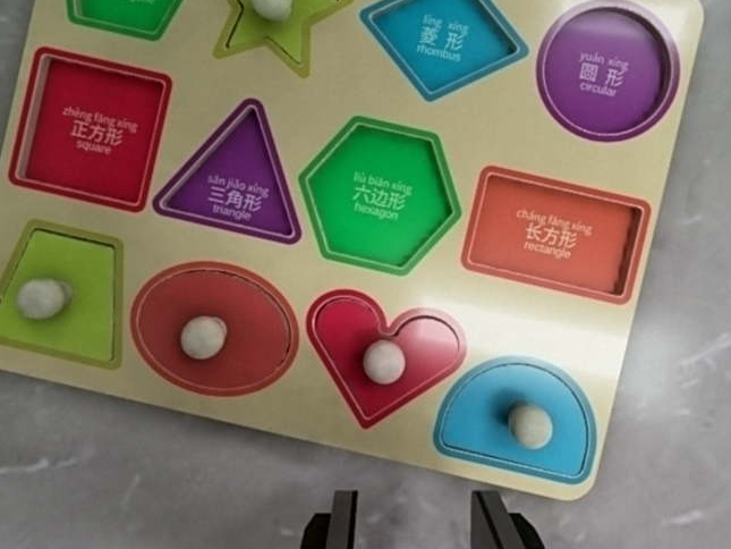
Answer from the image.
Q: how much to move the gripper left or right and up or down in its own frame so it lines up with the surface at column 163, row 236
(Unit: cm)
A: Left 8.4 centimetres, up 8.1 centimetres
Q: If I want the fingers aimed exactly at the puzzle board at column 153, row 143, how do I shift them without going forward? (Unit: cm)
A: Left 8.8 centimetres, up 11.2 centimetres
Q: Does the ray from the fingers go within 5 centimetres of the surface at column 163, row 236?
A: No
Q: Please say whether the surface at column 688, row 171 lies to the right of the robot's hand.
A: Yes
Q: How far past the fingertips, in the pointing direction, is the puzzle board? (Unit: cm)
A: Roughly 3.2 centimetres
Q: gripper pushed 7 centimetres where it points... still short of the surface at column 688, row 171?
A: No
